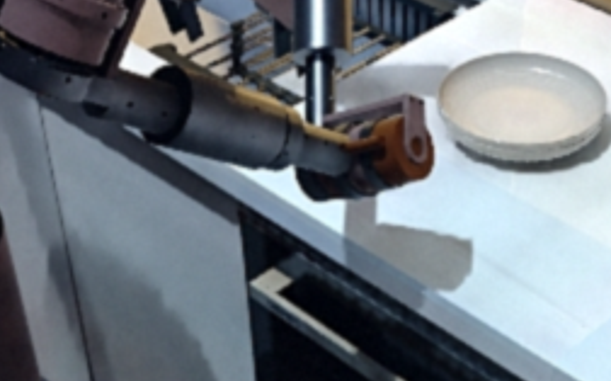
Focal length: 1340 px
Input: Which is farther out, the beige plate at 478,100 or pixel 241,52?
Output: For the beige plate at 478,100 versus pixel 241,52, the deeper object is pixel 241,52.
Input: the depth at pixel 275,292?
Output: Seen from the camera, pixel 275,292 lies at a depth of 1.51 m.
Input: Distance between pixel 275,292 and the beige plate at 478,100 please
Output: From pixel 275,292 to the beige plate at 478,100 it is 0.33 m.
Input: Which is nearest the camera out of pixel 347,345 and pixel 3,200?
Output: Measured from the camera, the closer of pixel 347,345 and pixel 3,200 is pixel 347,345.
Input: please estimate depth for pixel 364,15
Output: The camera is separated from pixel 364,15 by 1.95 m.
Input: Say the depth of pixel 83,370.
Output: Looking through the camera, pixel 83,370 is about 2.15 m away.
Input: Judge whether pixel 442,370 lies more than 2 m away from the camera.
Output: no
